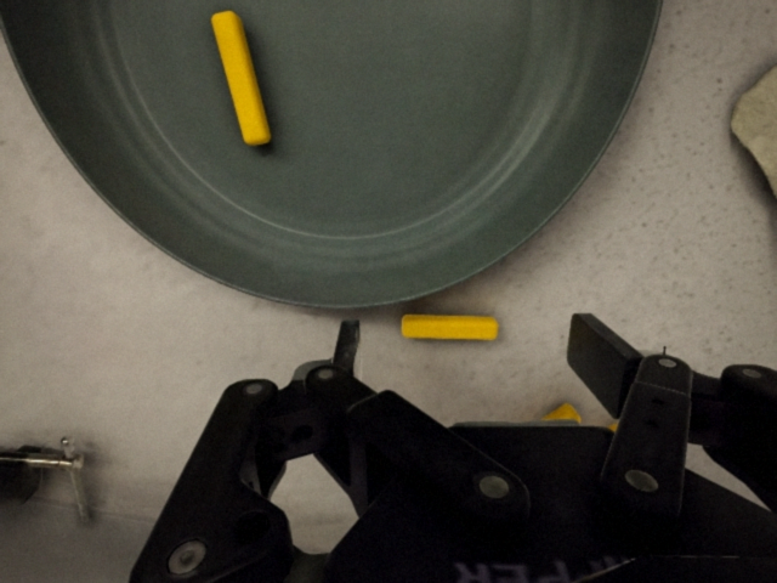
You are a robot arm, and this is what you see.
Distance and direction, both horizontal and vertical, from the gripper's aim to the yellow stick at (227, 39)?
left 3.8 inches and up 4.4 inches
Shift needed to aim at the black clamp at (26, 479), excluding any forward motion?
left 9.6 inches and down 4.7 inches
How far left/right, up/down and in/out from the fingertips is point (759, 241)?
right 6.8 inches, up 0.8 inches and forward 2.4 inches
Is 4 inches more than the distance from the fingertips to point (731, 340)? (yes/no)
no
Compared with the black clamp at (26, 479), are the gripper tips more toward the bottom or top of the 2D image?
top
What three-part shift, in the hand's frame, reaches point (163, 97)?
left 5.3 inches, up 3.6 inches and forward 2.4 inches
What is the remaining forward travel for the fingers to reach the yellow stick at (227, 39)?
1.8 inches
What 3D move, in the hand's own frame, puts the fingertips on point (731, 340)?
right 6.8 inches, down 1.5 inches and forward 2.4 inches
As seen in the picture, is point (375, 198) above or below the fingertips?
above
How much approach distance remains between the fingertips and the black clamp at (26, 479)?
1.7 inches
